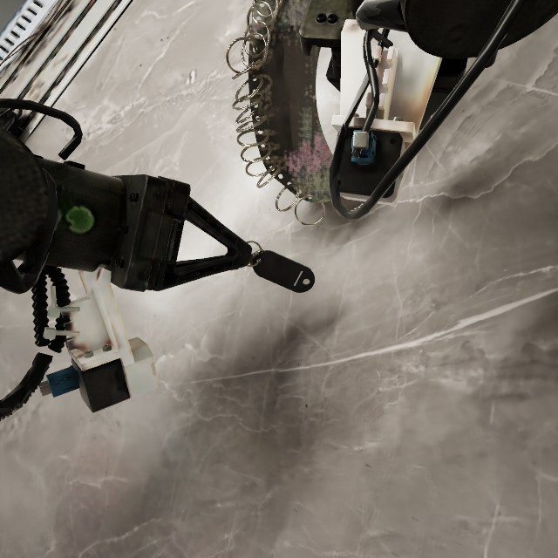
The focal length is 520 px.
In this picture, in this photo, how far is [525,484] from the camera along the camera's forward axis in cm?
35.9

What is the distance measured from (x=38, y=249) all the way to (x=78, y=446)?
277 millimetres

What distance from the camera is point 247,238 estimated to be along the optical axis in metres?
0.462

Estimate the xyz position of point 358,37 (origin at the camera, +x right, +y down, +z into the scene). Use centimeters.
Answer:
(4.0, -12.1, 26.4)

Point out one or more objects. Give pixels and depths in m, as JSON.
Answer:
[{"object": "black key tag", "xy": [296, 274], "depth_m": 0.394}]

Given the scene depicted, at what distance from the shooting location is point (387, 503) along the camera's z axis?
1.255 ft

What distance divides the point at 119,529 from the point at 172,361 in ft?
0.476

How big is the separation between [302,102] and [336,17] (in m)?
0.105

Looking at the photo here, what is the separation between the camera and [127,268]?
28.7 centimetres

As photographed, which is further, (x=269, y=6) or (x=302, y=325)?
(x=302, y=325)

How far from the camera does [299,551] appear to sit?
0.394 m

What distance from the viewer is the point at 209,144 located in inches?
19.49

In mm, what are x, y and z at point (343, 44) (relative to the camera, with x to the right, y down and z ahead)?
(33, -119, 267)

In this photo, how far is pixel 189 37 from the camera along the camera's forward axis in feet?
1.736

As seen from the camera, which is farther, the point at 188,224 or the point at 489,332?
the point at 188,224

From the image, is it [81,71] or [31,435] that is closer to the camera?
[31,435]

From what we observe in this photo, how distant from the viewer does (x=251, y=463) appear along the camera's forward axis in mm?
418

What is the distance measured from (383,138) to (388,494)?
0.871 ft
